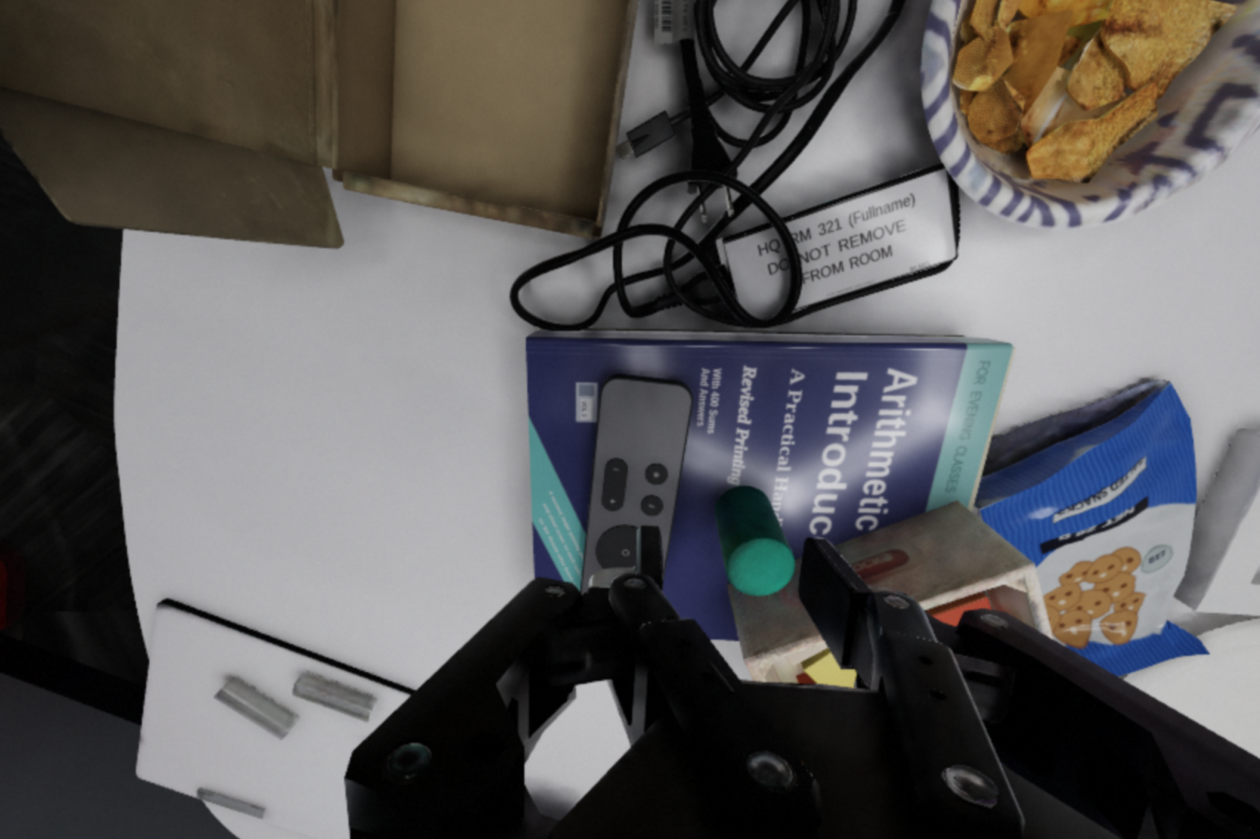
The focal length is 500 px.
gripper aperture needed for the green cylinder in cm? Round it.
3 centimeters.
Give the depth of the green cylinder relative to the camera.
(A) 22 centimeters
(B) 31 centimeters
A
